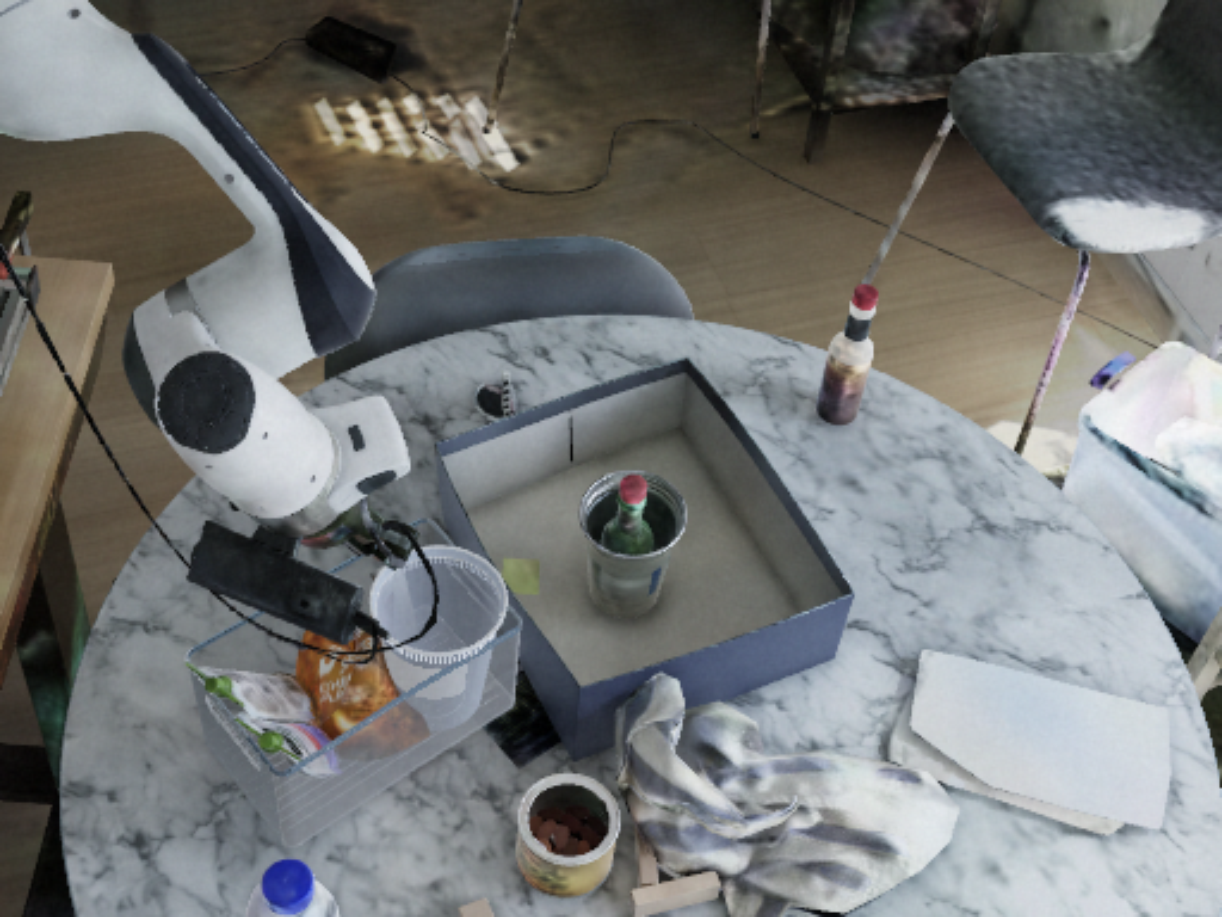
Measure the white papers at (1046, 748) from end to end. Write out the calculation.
Physical size ≈ 25.7 cm
Opposite edges: (890, 709), (1169, 780)
Size in pixels = √((1169 − 890)² + (780 − 709)²) = 288 px
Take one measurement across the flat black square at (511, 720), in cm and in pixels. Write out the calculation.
Physical size ≈ 5.6 cm
Opposite edges: (489, 735), (539, 702)
Size in pixels = √((539 − 489)² + (735 − 702)²) = 60 px
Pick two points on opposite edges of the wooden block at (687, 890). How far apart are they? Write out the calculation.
Physical size ≈ 7.9 cm
Opposite edges: (630, 905), (720, 882)
Size in pixels = √((720 − 630)² + (905 − 882)²) = 93 px
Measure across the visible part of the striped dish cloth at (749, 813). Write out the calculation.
Physical size ≈ 27.0 cm
Opposite edges: (615, 764), (913, 875)
Size in pixels = √((913 − 615)² + (875 − 764)²) = 318 px
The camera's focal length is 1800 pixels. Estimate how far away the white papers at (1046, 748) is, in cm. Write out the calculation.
Distance from the camera = focal length × physical size / size in pixels = 1800 × 25.7 / 288 = 160.6 cm
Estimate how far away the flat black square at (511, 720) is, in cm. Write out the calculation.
Distance from the camera = focal length × physical size / size in pixels = 1800 × 5.6 / 60 = 168.0 cm
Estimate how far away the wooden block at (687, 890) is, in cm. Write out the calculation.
Distance from the camera = focal length × physical size / size in pixels = 1800 × 7.9 / 93 = 152.9 cm
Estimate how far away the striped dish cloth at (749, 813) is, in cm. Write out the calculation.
Distance from the camera = focal length × physical size / size in pixels = 1800 × 27.0 / 318 = 152.8 cm
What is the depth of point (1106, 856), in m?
1.58
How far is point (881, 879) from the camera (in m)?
1.52
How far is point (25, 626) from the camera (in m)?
1.94
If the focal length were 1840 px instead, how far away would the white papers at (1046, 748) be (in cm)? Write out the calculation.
Distance from the camera = focal length × physical size / size in pixels = 1840 × 25.7 / 288 = 164.2 cm
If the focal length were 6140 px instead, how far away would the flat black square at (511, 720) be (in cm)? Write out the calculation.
Distance from the camera = focal length × physical size / size in pixels = 6140 × 5.6 / 60 = 573.1 cm
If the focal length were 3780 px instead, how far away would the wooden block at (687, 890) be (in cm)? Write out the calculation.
Distance from the camera = focal length × physical size / size in pixels = 3780 × 7.9 / 93 = 321.1 cm
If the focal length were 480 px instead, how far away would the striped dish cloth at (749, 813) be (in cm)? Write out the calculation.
Distance from the camera = focal length × physical size / size in pixels = 480 × 27.0 / 318 = 40.8 cm
